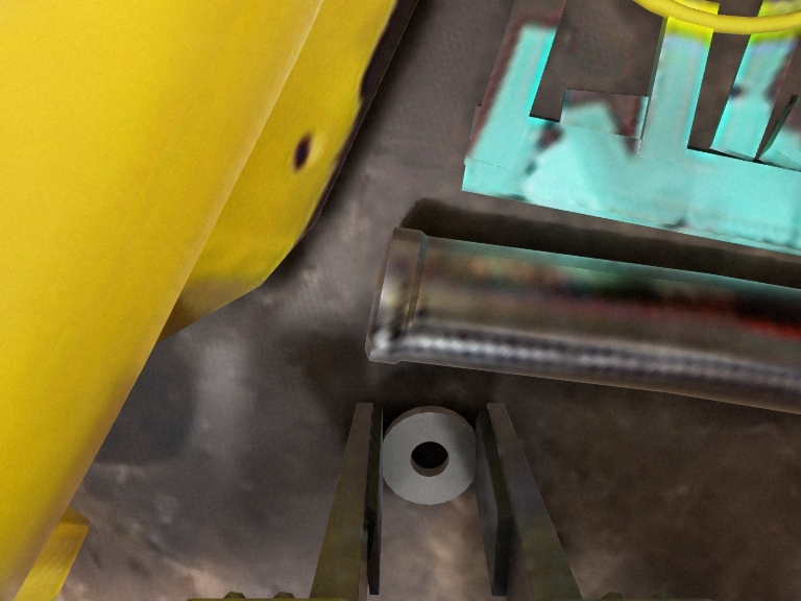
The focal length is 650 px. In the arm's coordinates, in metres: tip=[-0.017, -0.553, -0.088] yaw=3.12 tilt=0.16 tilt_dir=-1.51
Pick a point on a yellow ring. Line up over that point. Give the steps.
Yellow ring: pixel (737, 26)
Spot straight below the gripper: (429, 435)
Error right in the picture ≈ 0.069 m
Error up in the picture ≈ 0.104 m
Picture right, in the arm's axes = (cos(yaw), sin(yaw)) = (cos(3.12), sin(3.12)) = (-1.000, 0.022)
Picture up, in the arm's axes = (-sin(yaw), cos(yaw)) = (-0.022, -1.000)
Move = error right × picture right + error up × picture up = 0.069 × (-1.000, 0.022) + 0.104 × (-0.022, -1.000) = (-0.071, -0.102) m
Target = tip + move = (-0.017, -0.553) + (-0.071, -0.102) = (-0.088, -0.655) m
Distance to move = √((-0.071)² + (-0.102)²) = 0.124 m
Lined up already (within 0.02 m)? 0.124 ≥ 0.02, so no
